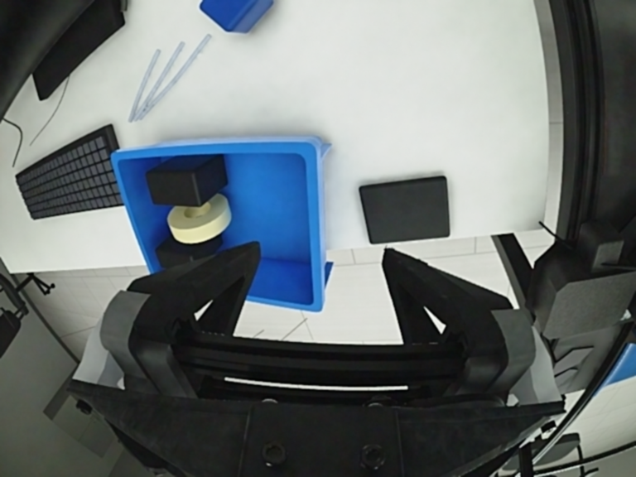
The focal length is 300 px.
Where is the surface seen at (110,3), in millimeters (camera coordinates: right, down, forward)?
(-243, -275, 217)

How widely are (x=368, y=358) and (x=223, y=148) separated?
8.33 inches

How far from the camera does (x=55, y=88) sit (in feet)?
0.990

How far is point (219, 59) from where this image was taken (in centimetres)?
26.0

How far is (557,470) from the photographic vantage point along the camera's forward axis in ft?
1.987

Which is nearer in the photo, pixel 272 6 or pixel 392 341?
pixel 272 6

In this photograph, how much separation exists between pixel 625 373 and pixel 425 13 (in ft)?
2.336

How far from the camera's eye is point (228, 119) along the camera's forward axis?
0.295m

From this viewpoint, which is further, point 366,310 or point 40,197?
point 366,310

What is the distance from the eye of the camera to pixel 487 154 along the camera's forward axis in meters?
0.252

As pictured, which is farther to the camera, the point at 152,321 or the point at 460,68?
the point at 460,68

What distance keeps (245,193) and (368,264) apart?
965 millimetres

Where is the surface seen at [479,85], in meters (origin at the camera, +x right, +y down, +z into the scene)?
(0.145, -0.137, 0.220)

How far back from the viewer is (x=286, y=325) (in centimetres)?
158.5

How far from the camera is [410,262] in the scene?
13.3cm

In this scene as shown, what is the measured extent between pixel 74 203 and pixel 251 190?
0.355m

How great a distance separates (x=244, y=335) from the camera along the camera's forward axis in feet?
5.714
